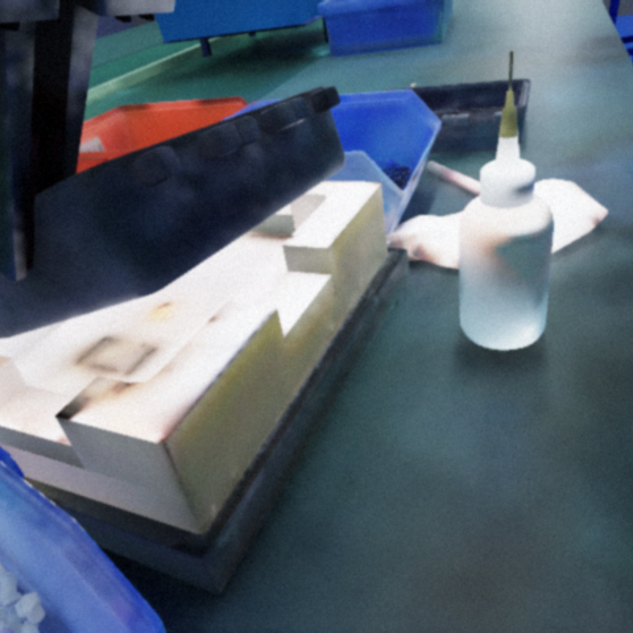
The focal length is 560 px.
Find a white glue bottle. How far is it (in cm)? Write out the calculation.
Pixel: (497, 256)
Opposite edges: (458, 271), (549, 271)
Size in pixels = 549 − 458 = 91 px
Real size ≈ 3.6 cm
Distance from the camera = focal length × real size / size in pixels = 560 × 3.6 / 91 = 22.2 cm
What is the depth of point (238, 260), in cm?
27.6
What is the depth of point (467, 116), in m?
0.430
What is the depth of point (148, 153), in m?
0.137
